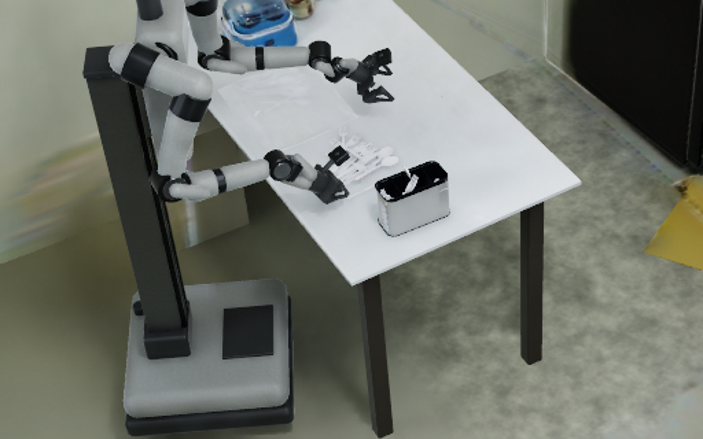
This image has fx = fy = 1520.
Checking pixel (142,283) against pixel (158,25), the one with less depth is pixel (158,25).
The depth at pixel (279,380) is 4.32 m.
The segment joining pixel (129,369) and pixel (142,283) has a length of 0.31 m.
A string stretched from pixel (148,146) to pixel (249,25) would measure 0.67 m.
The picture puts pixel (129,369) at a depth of 4.40 m.
